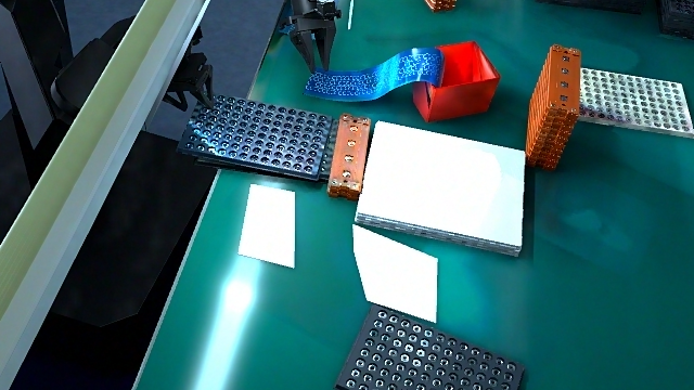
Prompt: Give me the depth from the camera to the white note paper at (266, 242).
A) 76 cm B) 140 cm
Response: B)

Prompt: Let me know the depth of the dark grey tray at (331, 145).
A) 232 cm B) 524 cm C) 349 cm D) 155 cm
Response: D)

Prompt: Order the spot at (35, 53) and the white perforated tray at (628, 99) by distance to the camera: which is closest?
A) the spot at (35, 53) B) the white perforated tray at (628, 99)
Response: A)

